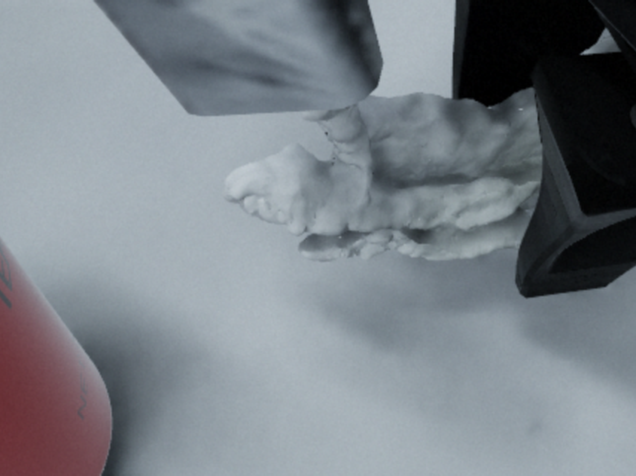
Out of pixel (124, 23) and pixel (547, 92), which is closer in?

pixel (124, 23)

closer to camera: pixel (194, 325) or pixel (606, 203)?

pixel (606, 203)

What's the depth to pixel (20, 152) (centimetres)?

26.7

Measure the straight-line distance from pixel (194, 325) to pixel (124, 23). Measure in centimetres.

16.1

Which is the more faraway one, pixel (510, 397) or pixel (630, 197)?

pixel (510, 397)

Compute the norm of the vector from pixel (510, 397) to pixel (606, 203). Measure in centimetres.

10.2

